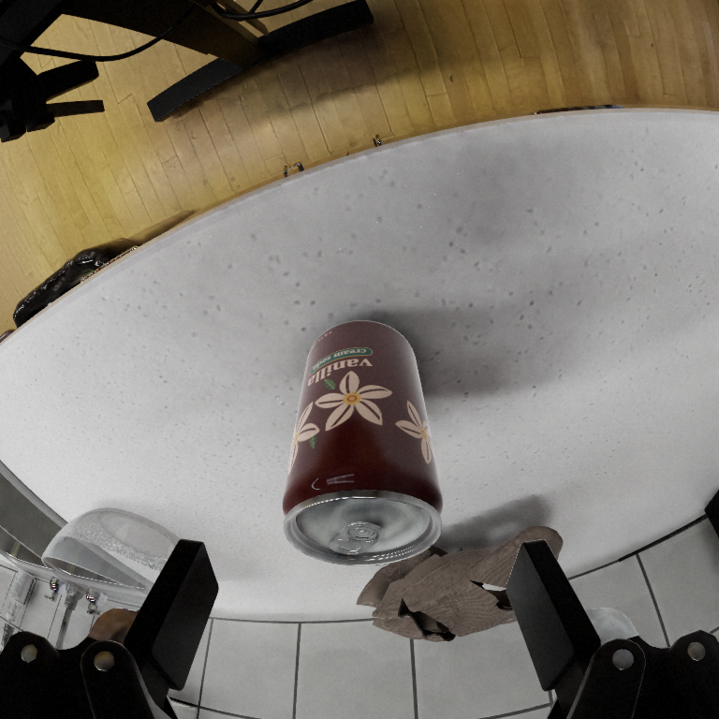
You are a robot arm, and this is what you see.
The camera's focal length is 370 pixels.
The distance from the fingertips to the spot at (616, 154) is 8 in.
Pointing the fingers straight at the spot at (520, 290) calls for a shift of 3 in to the right and 3 in up.
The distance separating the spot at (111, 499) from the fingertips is 14 in.
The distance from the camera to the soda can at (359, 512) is 4 in.
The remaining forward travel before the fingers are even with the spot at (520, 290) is 4 in.
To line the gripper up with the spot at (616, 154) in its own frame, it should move 5 in to the right and 6 in up.
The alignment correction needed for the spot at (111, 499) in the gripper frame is 10 in to the left and 6 in down.
